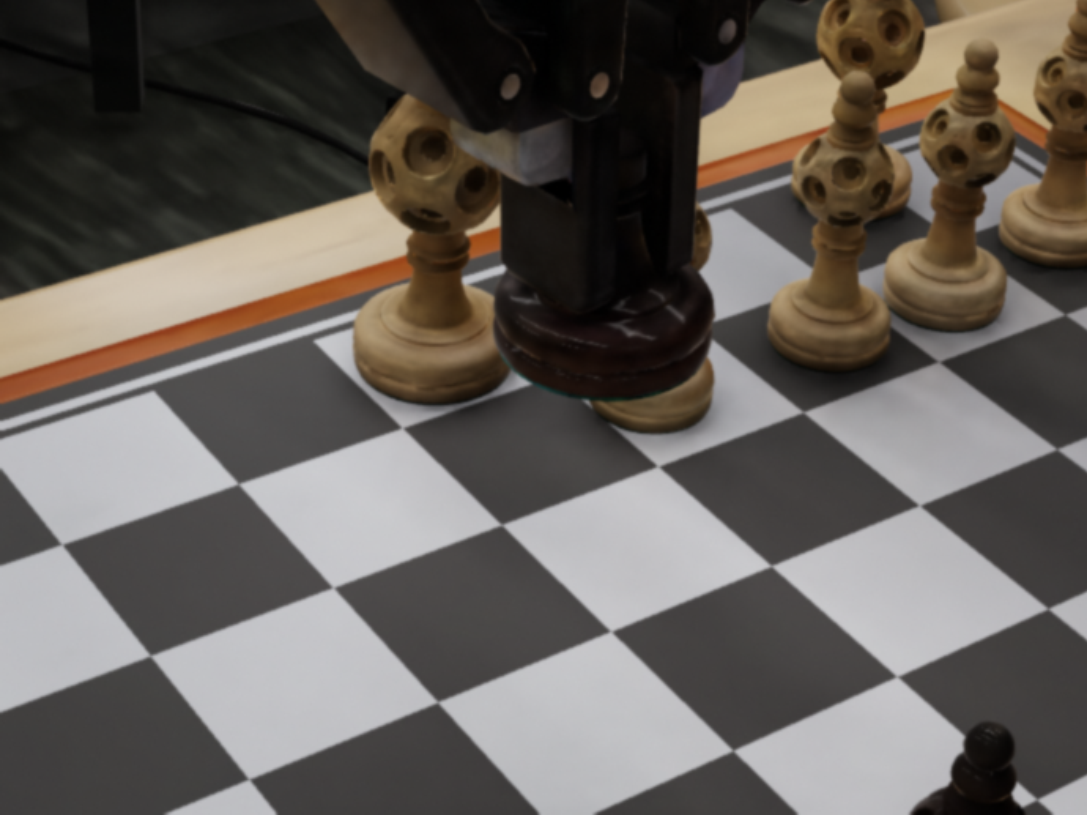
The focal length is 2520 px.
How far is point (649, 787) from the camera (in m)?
0.456
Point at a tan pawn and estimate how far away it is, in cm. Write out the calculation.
Pixel: (1062, 204)
Endpoints: (1055, 269), (1071, 14)
Size in pixels = sqrt((1071 - 1055)**2 + (269 - 14)**2) = 256 px
Actual size ~ 6.3 cm
Distance from the camera = focal length * actual size / size in pixels = 2520 * 6.3 / 256 = 62.0 cm
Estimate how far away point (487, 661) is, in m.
0.482
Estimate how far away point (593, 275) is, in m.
0.400
